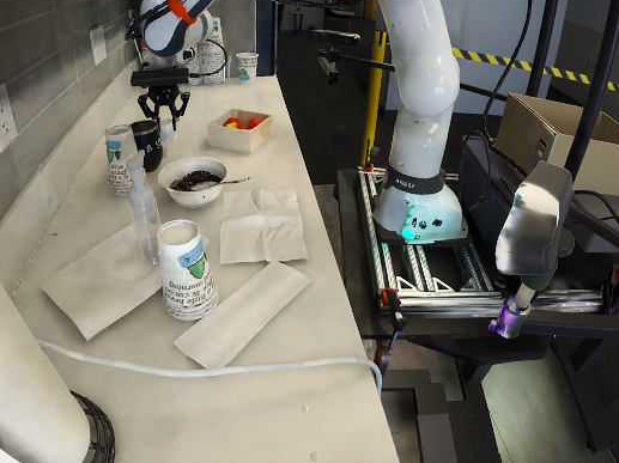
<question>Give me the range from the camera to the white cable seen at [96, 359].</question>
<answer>15.0 in</answer>
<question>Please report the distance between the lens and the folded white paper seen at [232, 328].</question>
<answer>22.0 in</answer>
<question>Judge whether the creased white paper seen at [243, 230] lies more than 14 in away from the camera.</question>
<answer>Yes</answer>
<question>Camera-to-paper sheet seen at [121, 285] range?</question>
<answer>23.9 in</answer>
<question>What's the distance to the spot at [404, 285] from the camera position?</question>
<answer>29.7 in</answer>
